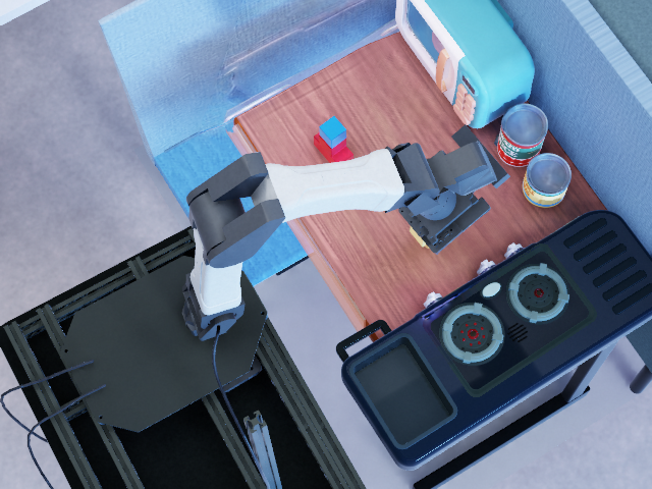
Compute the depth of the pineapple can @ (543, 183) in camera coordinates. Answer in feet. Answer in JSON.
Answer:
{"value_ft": 6.7}
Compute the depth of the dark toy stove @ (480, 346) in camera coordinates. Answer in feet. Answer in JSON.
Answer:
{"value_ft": 6.4}
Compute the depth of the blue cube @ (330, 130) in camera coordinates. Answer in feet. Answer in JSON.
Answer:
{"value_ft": 6.6}
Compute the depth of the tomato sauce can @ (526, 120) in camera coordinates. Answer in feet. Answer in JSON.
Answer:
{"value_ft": 6.7}
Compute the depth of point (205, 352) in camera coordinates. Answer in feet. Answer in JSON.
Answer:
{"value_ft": 6.5}
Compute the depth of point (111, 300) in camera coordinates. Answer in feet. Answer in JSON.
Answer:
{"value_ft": 6.6}
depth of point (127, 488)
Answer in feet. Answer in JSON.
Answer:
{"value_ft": 6.4}
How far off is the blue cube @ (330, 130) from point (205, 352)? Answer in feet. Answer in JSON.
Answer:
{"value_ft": 1.2}
